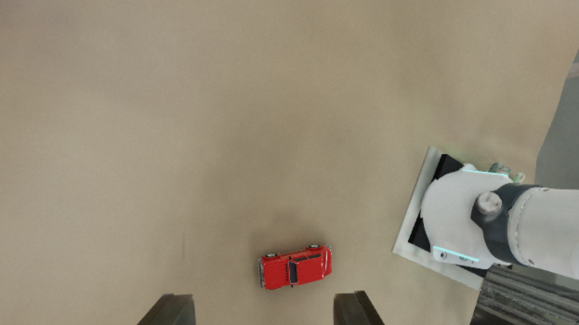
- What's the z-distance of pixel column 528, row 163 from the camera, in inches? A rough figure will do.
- Approx. 27 in.
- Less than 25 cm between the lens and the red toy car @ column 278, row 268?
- No.
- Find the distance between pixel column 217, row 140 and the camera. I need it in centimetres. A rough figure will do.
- Approx. 42 cm.
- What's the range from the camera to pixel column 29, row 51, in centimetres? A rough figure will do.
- Approx. 34 cm.
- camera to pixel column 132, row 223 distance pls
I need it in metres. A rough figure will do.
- Approx. 0.39 m.
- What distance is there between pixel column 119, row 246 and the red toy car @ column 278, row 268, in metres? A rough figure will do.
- Approx. 0.21 m.
